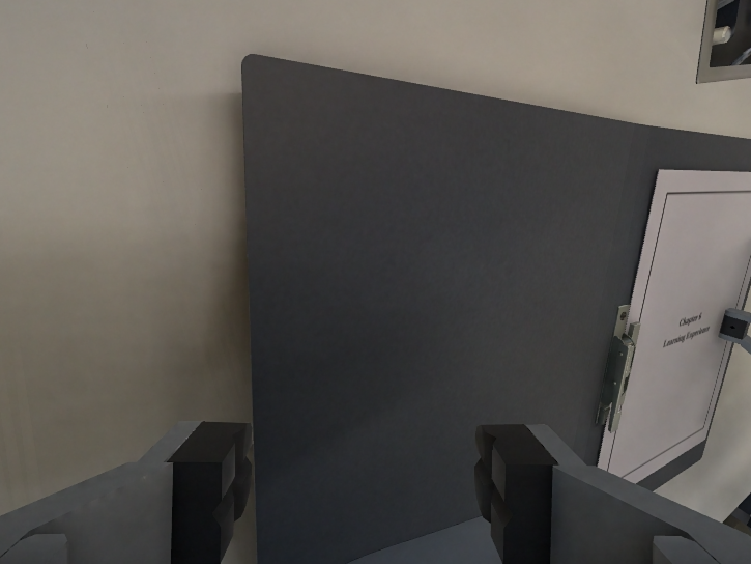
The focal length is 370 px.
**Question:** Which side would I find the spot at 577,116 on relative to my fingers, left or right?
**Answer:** right

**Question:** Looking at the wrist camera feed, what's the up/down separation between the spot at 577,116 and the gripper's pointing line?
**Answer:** 11.3 cm up

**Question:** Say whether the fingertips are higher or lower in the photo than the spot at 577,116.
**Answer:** lower

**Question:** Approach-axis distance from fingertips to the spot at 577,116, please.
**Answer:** 11.7 cm

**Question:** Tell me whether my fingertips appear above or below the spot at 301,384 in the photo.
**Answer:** below

